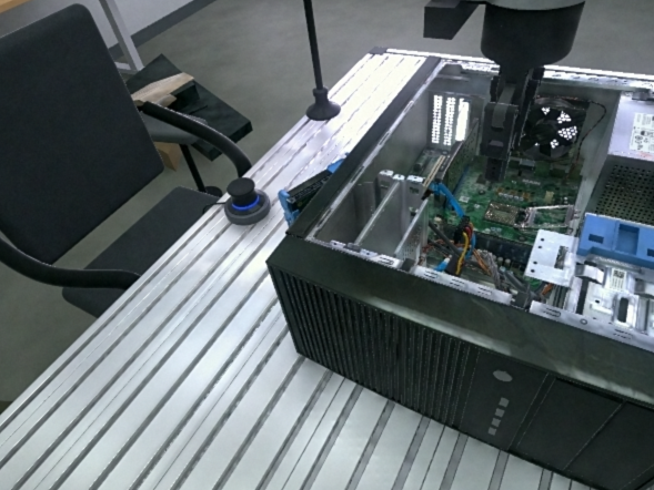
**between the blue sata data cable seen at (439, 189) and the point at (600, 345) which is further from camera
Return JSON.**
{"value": "blue sata data cable seen at (439, 189)"}

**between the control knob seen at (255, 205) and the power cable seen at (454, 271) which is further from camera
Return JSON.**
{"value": "control knob"}

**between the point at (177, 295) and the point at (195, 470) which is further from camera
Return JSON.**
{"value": "point at (177, 295)"}

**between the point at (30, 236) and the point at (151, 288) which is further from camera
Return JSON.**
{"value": "point at (30, 236)"}

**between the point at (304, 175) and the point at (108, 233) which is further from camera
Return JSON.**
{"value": "point at (108, 233)"}

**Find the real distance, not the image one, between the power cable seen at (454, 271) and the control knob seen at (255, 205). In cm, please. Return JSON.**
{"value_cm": 39.1}

